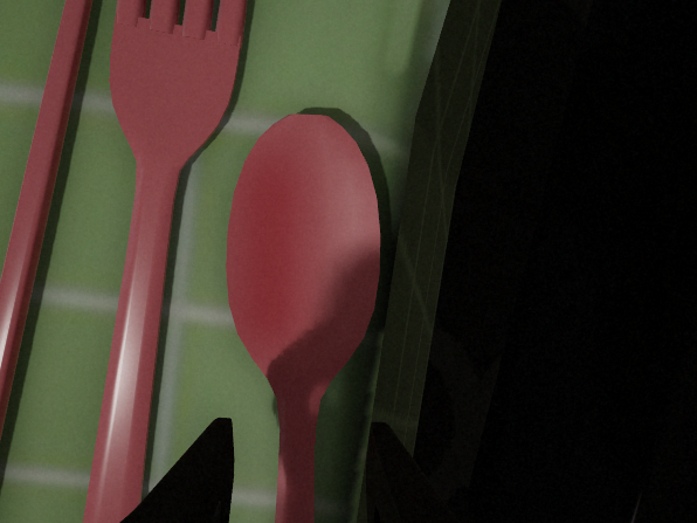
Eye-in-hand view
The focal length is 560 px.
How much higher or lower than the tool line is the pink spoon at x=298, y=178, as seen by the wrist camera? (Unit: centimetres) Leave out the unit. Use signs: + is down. -4.2
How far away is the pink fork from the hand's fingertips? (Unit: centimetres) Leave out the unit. 7.1
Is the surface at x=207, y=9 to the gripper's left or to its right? left
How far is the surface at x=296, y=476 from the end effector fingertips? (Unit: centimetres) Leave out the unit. 2.2
